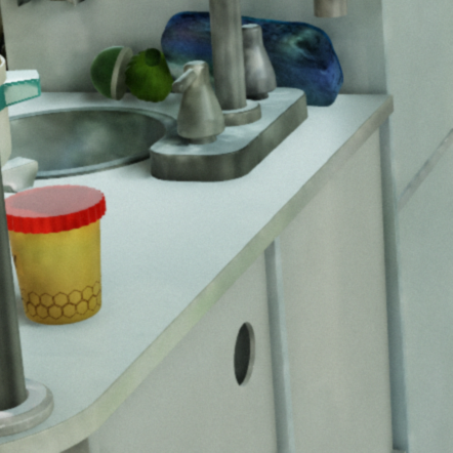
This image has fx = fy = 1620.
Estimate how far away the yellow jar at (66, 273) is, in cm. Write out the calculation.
Actual span ~ 3.9 cm
Edge pixels: (17, 280), (101, 269)
Span in the image = sqrt((101 - 17)**2 + (280 - 269)**2) = 85 px
Depth = focal length * actual span / span in the image = 1620 * 3.9 / 85 = 74.3 cm
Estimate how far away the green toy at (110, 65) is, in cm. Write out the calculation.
Actual span ~ 3.6 cm
Edge pixels: (105, 96), (114, 46)
Span in the image = sqrt((114 - 105)**2 + (96 - 46)**2) = 51 px
Depth = focal length * actual span / span in the image = 1620 * 3.6 / 51 = 114.4 cm
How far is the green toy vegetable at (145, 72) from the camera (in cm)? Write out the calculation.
Actual span ~ 3.7 cm
Edge pixels: (138, 52), (157, 102)
Span in the image = sqrt((157 - 138)**2 + (102 - 52)**2) = 53 px
Depth = focal length * actual span / span in the image = 1620 * 3.7 / 53 = 113.1 cm
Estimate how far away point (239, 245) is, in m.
0.831
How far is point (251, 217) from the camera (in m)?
0.872
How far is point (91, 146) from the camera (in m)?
1.128
